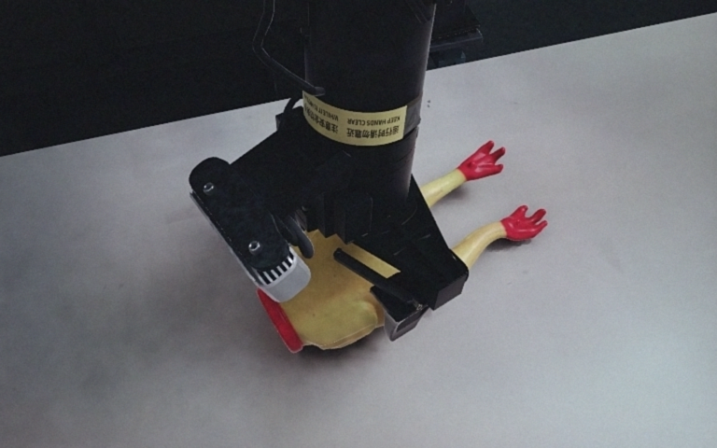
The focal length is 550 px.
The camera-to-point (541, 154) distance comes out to 18.9 inches.
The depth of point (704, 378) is 14.5 inches.
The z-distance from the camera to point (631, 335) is 15.2 inches.
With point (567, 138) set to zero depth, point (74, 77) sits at 5.2 inches.
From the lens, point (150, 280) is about 16.3 inches away.
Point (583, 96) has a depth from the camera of 20.5 inches.
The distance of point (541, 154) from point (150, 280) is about 13.5 inches.
